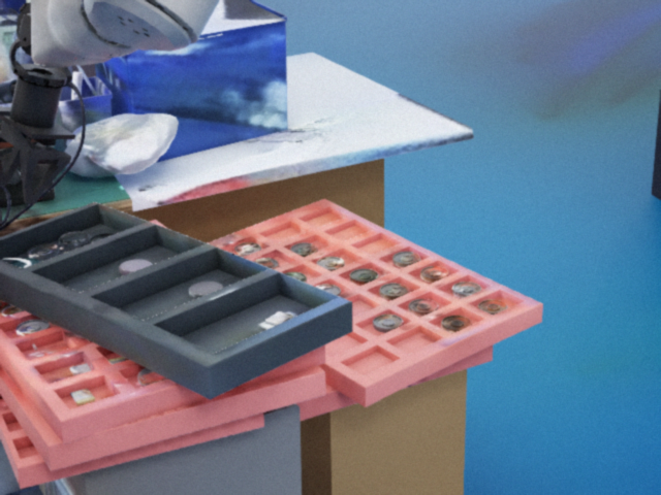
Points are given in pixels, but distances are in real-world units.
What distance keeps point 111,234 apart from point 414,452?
56.5 cm

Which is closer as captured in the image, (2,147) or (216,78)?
(2,147)

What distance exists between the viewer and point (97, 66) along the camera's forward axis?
2.396 m

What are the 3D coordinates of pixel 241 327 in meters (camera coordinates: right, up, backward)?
(-0.111, -0.100, -1.785)

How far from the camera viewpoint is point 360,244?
232.2 cm

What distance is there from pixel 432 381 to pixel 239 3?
757mm

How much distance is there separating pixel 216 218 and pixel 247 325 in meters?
0.728

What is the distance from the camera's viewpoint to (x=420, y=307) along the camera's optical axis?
2.118m

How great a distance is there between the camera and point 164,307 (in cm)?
184.3

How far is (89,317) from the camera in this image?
1770mm

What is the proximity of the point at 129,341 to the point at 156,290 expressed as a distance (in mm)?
176

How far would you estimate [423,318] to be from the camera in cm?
208.4

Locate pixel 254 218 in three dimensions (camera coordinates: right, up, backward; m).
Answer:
(-0.134, 0.052, -2.530)

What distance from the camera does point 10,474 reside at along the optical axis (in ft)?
6.516

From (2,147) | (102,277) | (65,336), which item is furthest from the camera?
(2,147)

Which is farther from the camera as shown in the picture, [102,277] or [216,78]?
[216,78]

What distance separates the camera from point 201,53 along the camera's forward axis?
2.350 m
